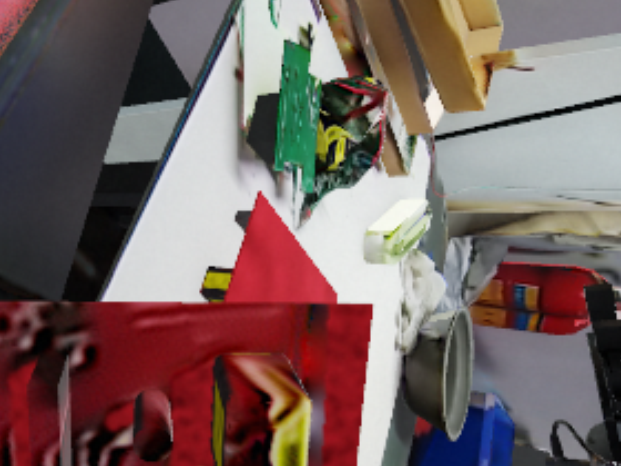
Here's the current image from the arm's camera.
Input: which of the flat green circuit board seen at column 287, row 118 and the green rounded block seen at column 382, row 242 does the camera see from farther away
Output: green rounded block
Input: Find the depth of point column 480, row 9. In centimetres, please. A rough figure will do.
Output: 81
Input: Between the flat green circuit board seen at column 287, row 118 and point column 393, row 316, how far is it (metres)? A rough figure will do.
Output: 0.46
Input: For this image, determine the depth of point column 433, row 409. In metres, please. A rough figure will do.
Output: 0.86
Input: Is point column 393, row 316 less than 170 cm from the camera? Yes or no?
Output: yes
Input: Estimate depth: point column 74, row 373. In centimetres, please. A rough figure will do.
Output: 17
